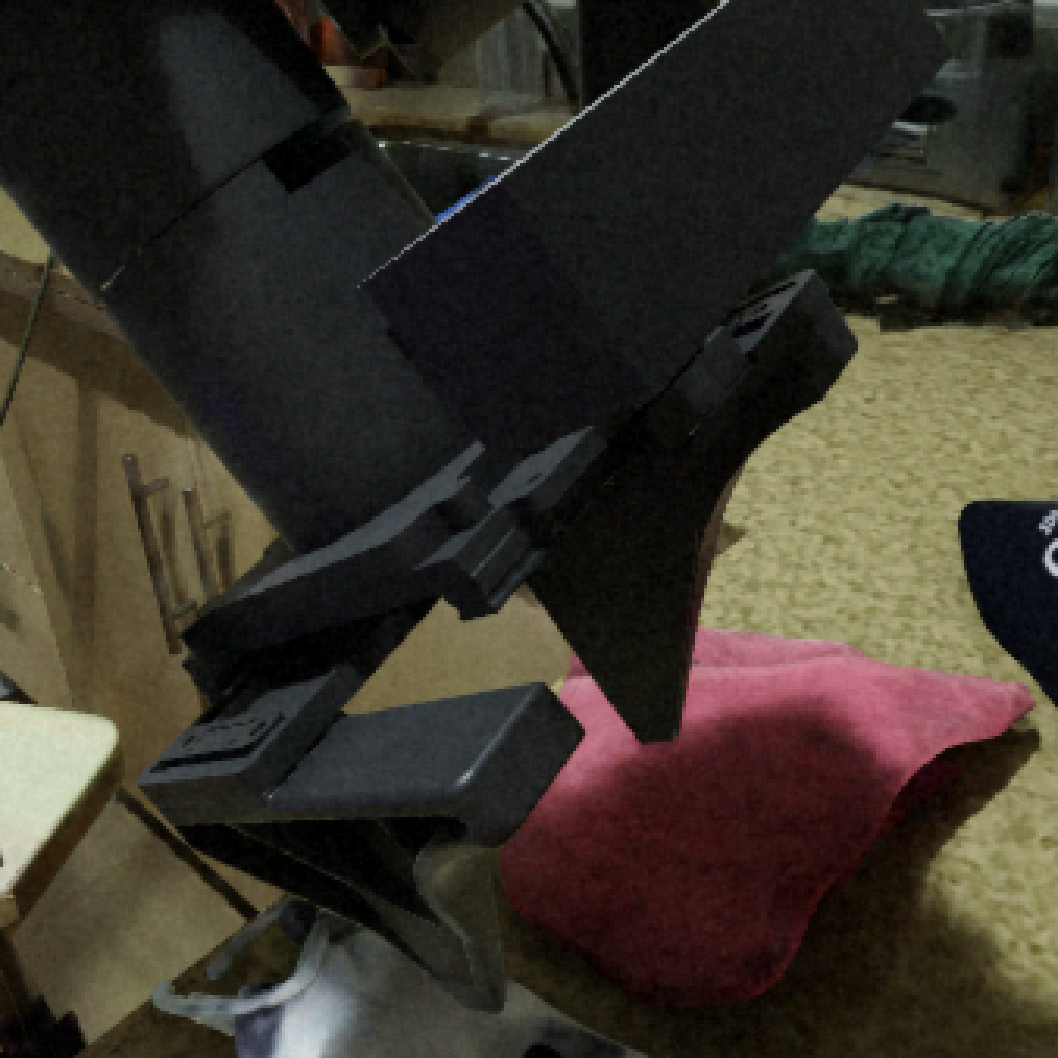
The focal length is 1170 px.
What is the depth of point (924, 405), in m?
0.591
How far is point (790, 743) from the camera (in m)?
0.344
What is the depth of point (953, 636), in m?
0.431
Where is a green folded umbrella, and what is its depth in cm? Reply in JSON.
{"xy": [906, 258], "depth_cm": 65.9}
